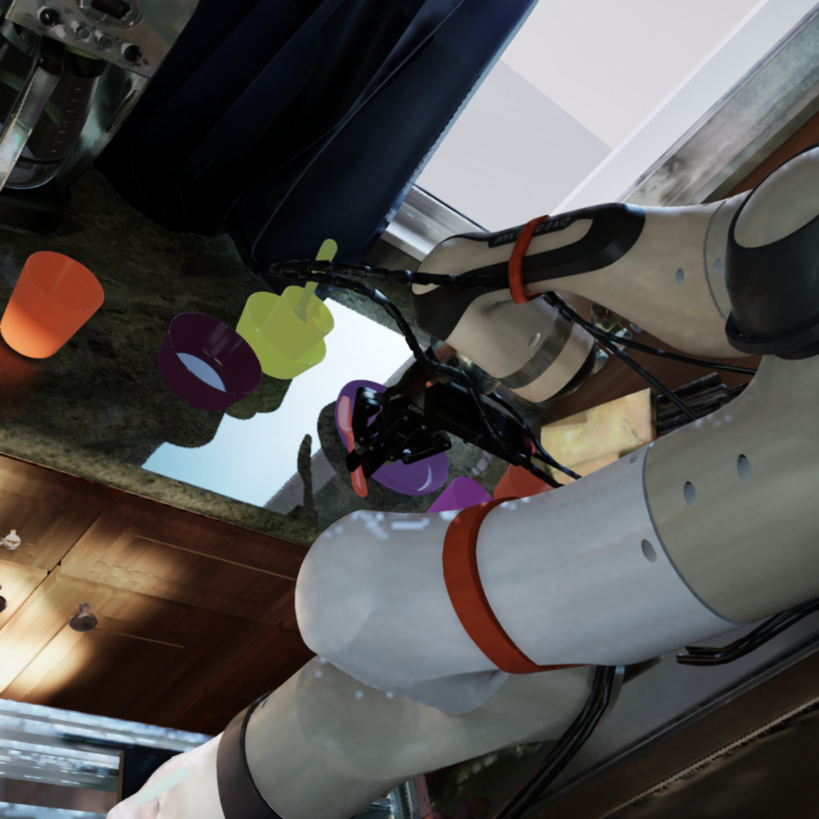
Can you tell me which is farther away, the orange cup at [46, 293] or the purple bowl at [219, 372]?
the purple bowl
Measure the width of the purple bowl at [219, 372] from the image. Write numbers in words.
twelve centimetres
